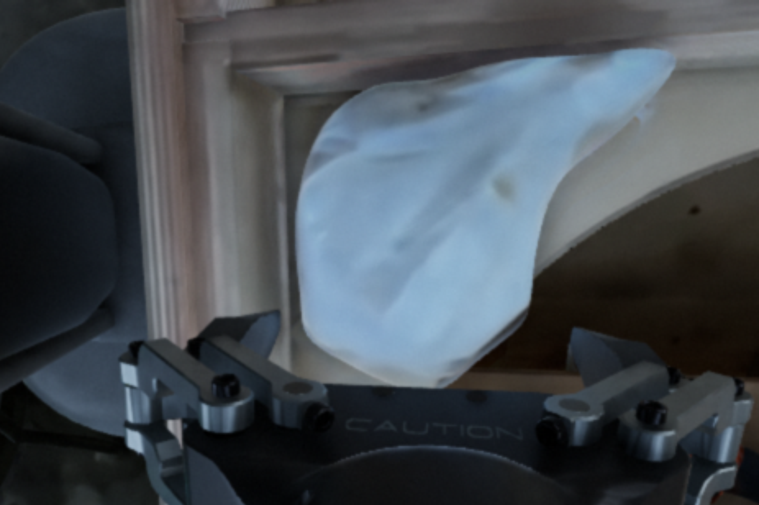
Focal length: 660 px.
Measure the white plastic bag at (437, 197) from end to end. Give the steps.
Actual size: about 13.6 cm
Edge pixels: (341, 360), (520, 59)
Size in pixels = sqrt((520 - 341)^2 + (360 - 59)^2) = 350 px
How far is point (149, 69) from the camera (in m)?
0.25
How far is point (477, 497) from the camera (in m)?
0.08
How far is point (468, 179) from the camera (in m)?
0.23
